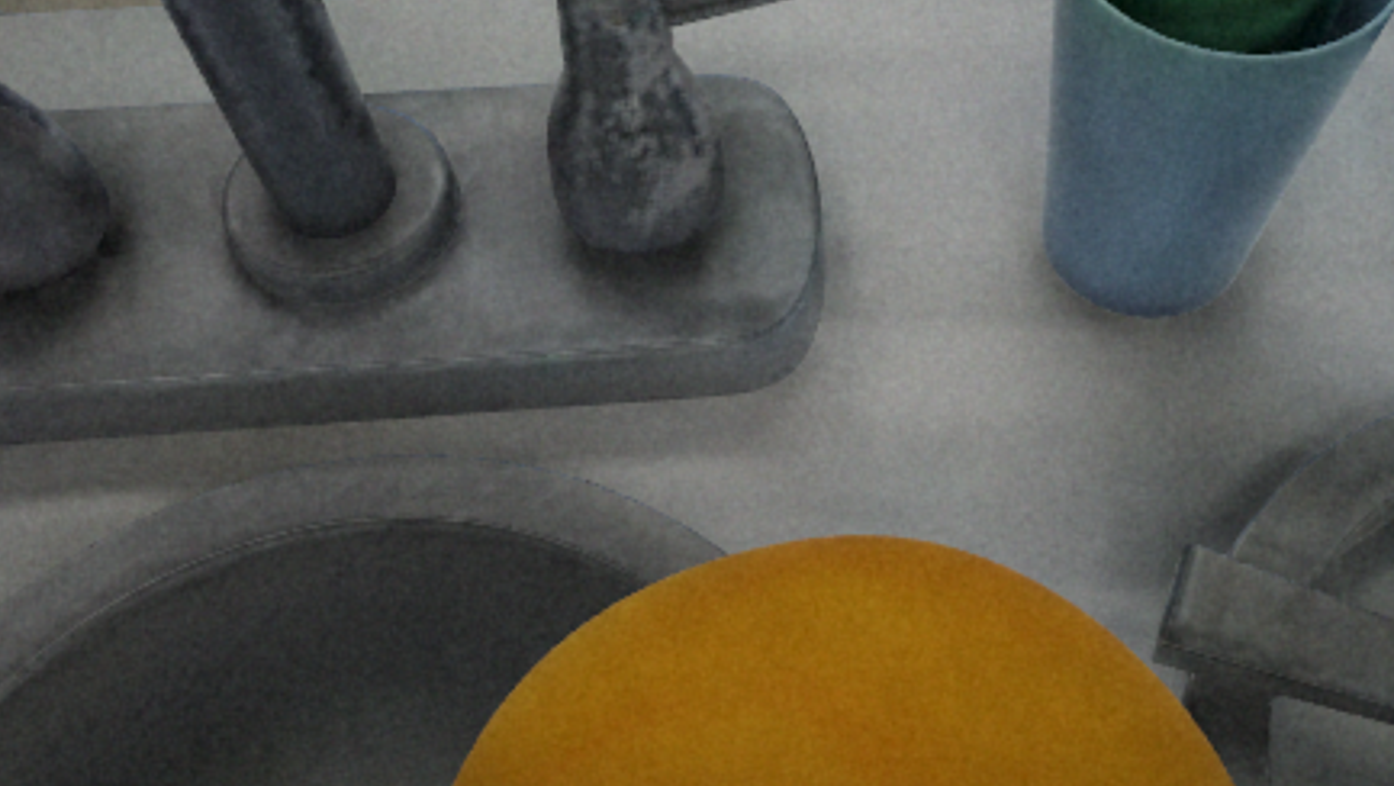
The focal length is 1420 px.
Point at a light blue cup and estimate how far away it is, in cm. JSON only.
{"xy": [1212, 124], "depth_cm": 19.6}
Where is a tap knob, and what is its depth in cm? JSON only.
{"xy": [648, 182], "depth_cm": 21.2}
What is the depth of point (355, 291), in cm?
22.5
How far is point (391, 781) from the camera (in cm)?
25.1
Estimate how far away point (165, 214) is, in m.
0.23
